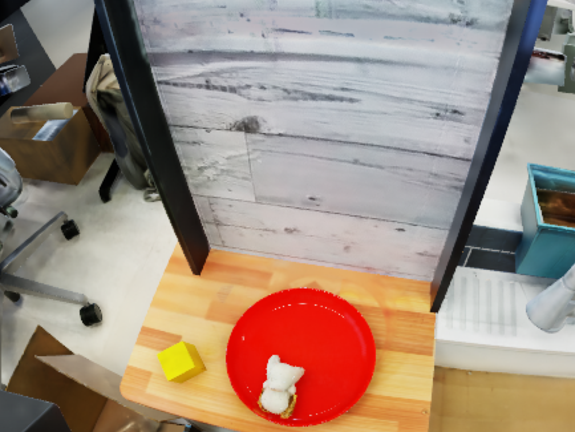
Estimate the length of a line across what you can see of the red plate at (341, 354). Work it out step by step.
Real span: about 18.4 cm
Opposite edges: (226, 356), (375, 356)
Apparent span = 375 - 226 = 149 px
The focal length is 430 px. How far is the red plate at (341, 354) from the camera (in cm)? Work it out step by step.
Distance = focal length * real span / apparent span = 430 * 18.4 / 149 = 53.1 cm
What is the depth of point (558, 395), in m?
0.574
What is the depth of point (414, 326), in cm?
55.4
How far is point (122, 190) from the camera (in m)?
1.500
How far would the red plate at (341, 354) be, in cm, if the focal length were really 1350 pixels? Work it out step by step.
Distance = focal length * real span / apparent span = 1350 * 18.4 / 149 = 166.7 cm
